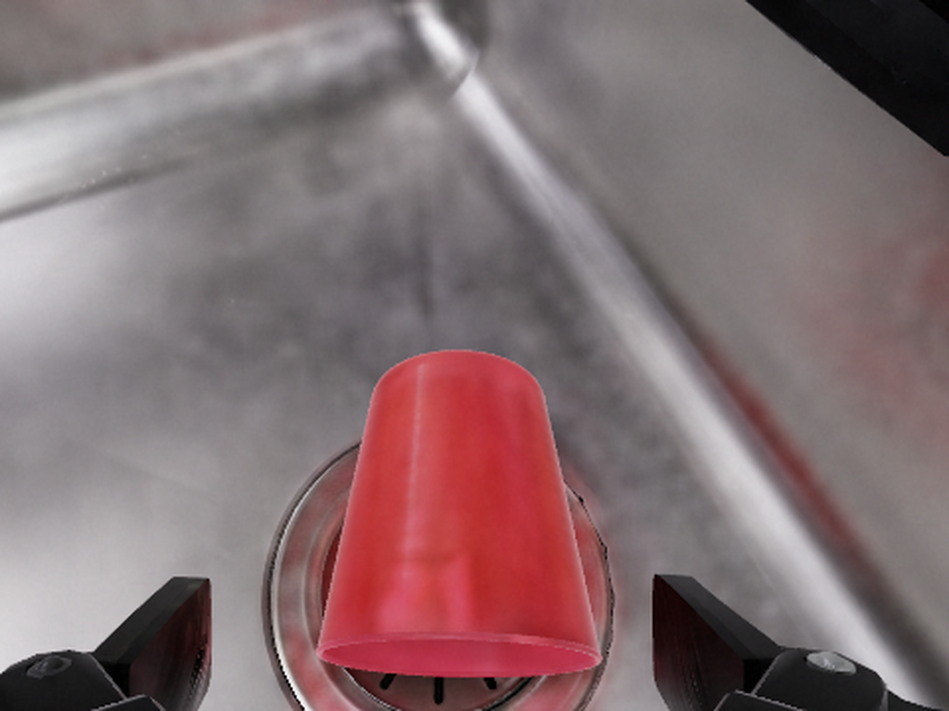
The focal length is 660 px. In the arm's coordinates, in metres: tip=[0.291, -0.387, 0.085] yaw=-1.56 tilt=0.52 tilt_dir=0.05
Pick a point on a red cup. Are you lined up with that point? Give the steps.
Red cup: pixel (483, 532)
Where the gripper would land: (434, 615)
Error right in the image ≈ 0.012 m
Error up in the image ≈ 0.020 m
Image right, in the arm's axes = (cos(yaw), sin(yaw)) = (cos(-1.56), sin(-1.56)) = (0.011, -1.000)
Image up, in the arm's axes = (-sin(yaw), cos(yaw)) = (1.000, 0.011)
Move = error right · image right + error up · image up = 0.012 · (0.011, -1.000) + 0.020 · (1.000, 0.011) = (0.020, -0.012) m
Goal = tip + move = (0.291, -0.387) + (0.020, -0.012) = (0.311, -0.399) m
Distance to move = √(0.020² + (-0.012)²) = 0.023 m
Lined up (within 0.02 m)? 0.023 ≥ 0.02, so no
